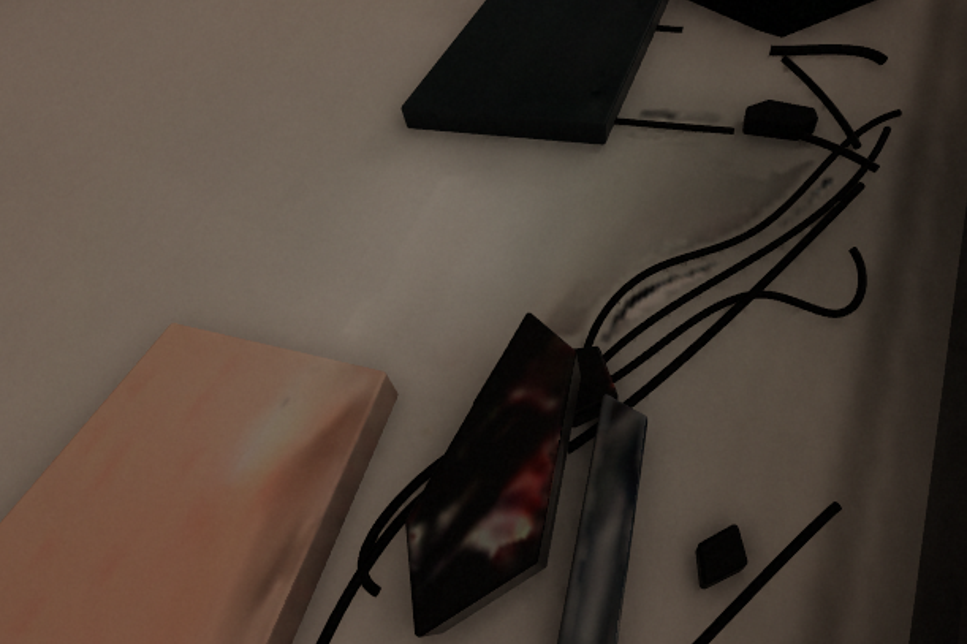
How long do you think the dark angular block @ <469, 511> is in cm? Leave out the unit. -> 10.7
The dark angular block @ <469, 511> width in cm? Leave out the unit. -> 4.8
Please tell me the depth of the dark angular block @ <469, 511> as seen from the camera. Report lengths in cm. Leave out the unit. -> 23.7
